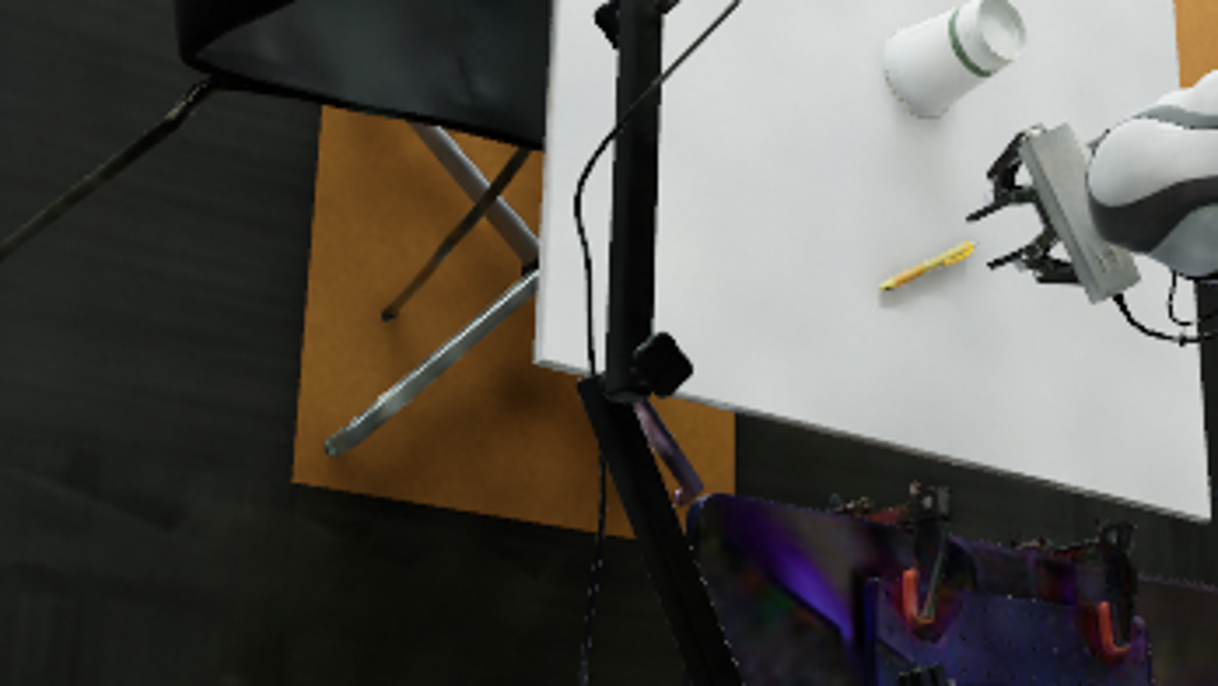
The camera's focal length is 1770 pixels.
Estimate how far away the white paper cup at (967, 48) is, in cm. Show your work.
Actual size: about 13.1 cm
Edges: (889, 88), (1023, 21)
Apparent size = sqrt((1023 - 889)^2 + (88 - 21)^2) = 150 px
Distance = focal length * actual size / apparent size = 1770 * 13.1 / 150 = 154.6 cm
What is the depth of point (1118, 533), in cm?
144.2
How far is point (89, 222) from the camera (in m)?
1.901
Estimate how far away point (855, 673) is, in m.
1.299
